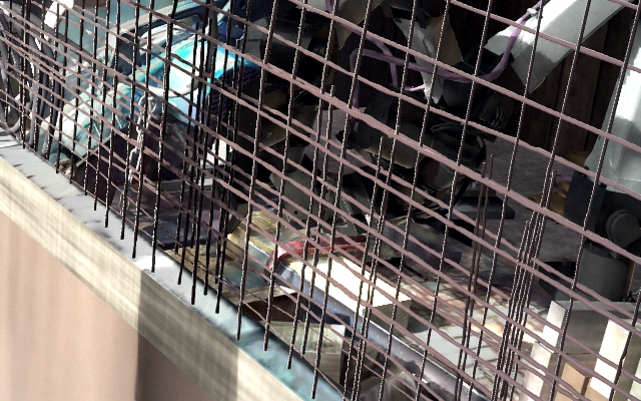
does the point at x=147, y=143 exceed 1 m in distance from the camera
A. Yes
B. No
A
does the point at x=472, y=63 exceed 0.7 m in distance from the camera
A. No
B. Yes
B
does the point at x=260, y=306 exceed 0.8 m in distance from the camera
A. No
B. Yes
B
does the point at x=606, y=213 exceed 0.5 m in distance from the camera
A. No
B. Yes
B
